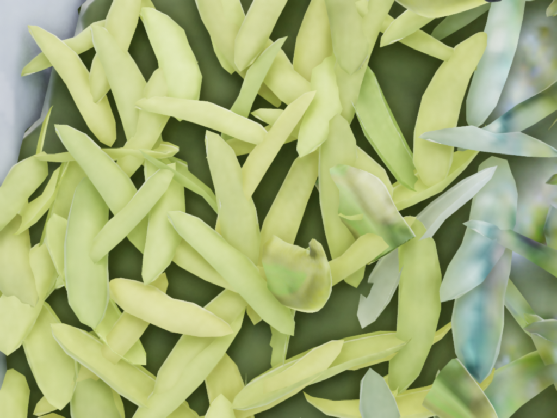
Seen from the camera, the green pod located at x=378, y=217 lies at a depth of 17 cm.
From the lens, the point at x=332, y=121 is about 18 cm away.
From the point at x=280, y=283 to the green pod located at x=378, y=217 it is 3 cm.
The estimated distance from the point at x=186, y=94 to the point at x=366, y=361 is 9 cm.
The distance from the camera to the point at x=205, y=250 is 18 cm.
